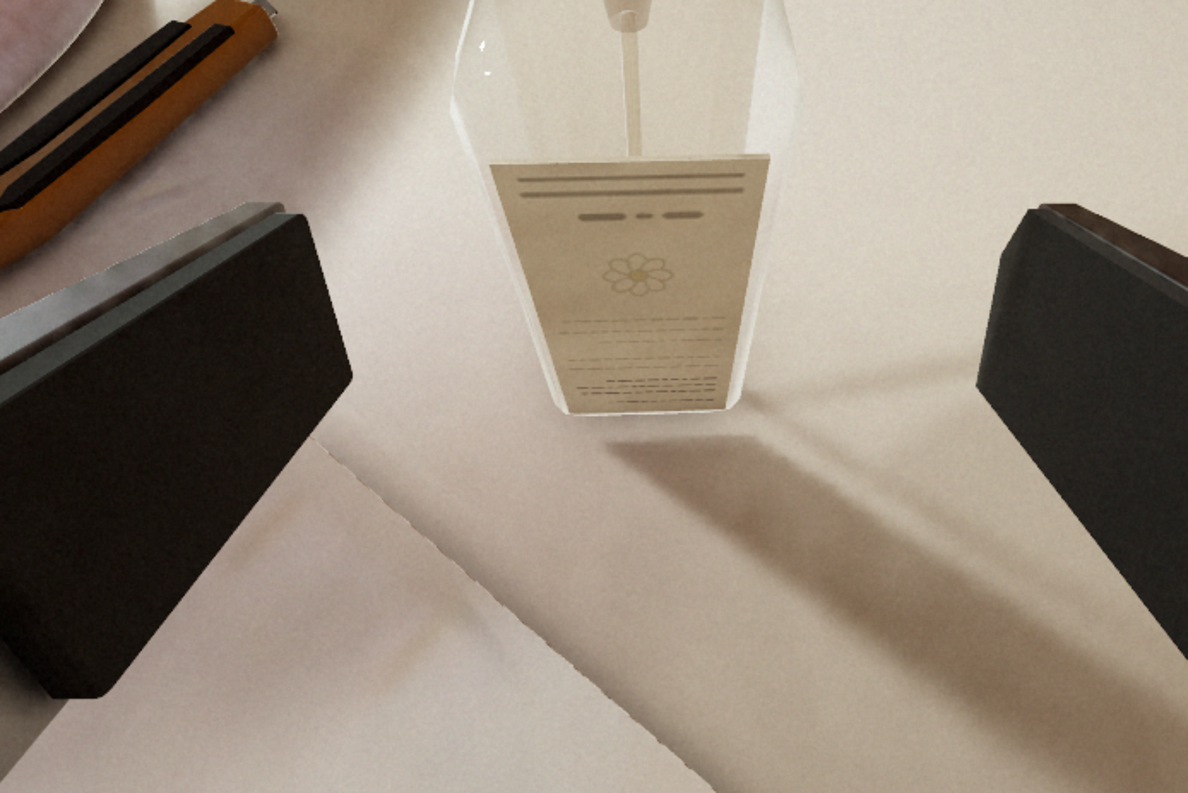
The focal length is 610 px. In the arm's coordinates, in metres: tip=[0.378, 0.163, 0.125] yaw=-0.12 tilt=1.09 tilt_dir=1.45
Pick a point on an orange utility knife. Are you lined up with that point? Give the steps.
Orange utility knife: pixel (23, 187)
Going straight down, the gripper lands at: (666, 506)
Offset right in the picture: about -0.192 m
Offset up in the picture: about 0.093 m
Picture right, in the arm's axes = (cos(yaw), sin(yaw)) = (cos(-0.12), sin(-0.12)) = (0.993, -0.120)
Picture up, in the arm's axes = (-sin(yaw), cos(yaw)) = (0.120, 0.993)
Move = offset right * picture right + offset up * picture up = -0.192 * (0.993, -0.120) + 0.093 * (0.120, 0.993) = (-0.179, 0.115) m
Target = tip + move = (0.378, 0.163) + (-0.179, 0.115) = (0.199, 0.278) m
Length of the move = sqrt((-0.179)^2 + 0.115^2) = 0.213 m
Lined up (within 0.02 m)? 0.213 >= 0.02, so no
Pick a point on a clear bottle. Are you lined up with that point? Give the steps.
Clear bottle: pixel (582, 146)
Going straight down, the gripper lands at: (666, 506)
Offset right in the picture: about -0.012 m
Offset up in the picture: about 0.022 m
Picture right, in the arm's axes = (cos(yaw), sin(yaw)) = (cos(-0.12), sin(-0.12)) = (0.993, -0.120)
Picture up, in the arm's axes = (-sin(yaw), cos(yaw)) = (0.120, 0.993)
Move = offset right * picture right + offset up * picture up = -0.012 * (0.993, -0.120) + 0.022 * (0.120, 0.993) = (-0.009, 0.023) m
Target = tip + move = (0.378, 0.163) + (-0.009, 0.023) = (0.369, 0.186) m
Length of the move = sqrt((-0.009)^2 + 0.023^2) = 0.025 m
Lined up (within 0.02 m)? 0.025 >= 0.02, so no
